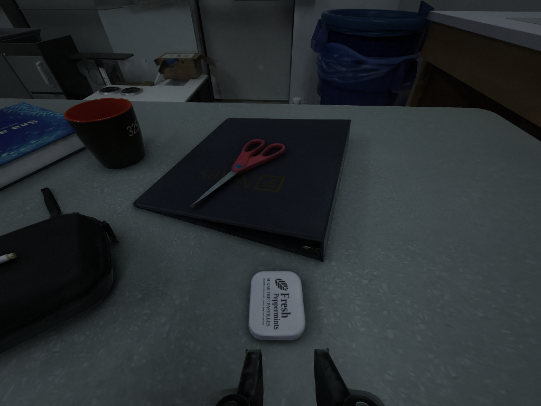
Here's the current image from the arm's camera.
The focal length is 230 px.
The left/right displacement of the red scissors seen at <250, 160> relative to the tool tip is 0.039m to the left.
Measured along the approach axis, the fingertips are short of the small white case seen at <284, 287> by 0.098m.
To aim the arm at the black cup seen at <109, 128>, jog it 0.238m to the left and 0.222m up.
The in-plane displacement between the gripper axis and pixel <92, 232> amounts to 0.182m to the left and 0.072m up.
To line the gripper up with pixel <158, 192>, it should move 0.166m to the left and 0.130m up.
Measured from the fingertips, pixel <325, 264> is 0.145m away.
